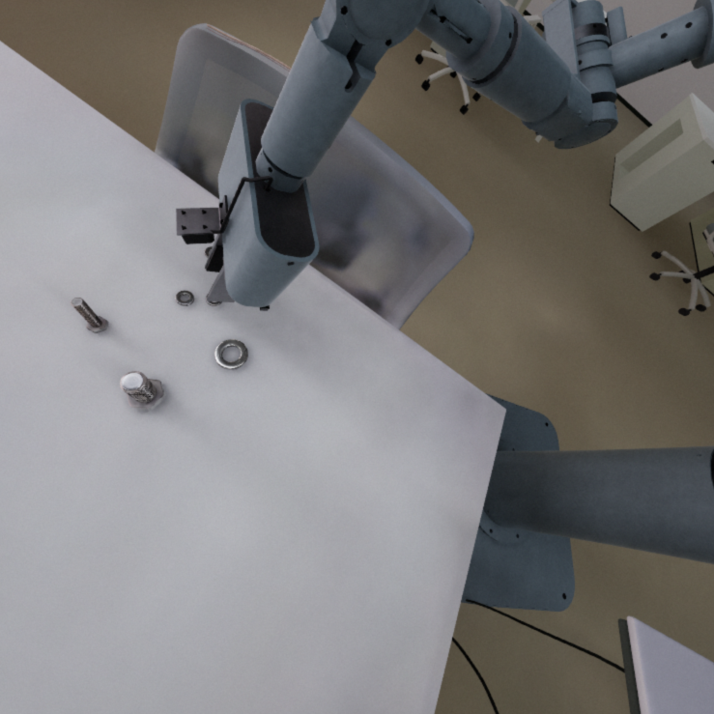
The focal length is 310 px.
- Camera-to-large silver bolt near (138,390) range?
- 30.0 centimeters
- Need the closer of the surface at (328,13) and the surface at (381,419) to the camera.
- The surface at (328,13)
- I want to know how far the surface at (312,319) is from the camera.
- 44.4 centimeters
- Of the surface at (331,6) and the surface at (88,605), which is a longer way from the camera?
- The surface at (88,605)
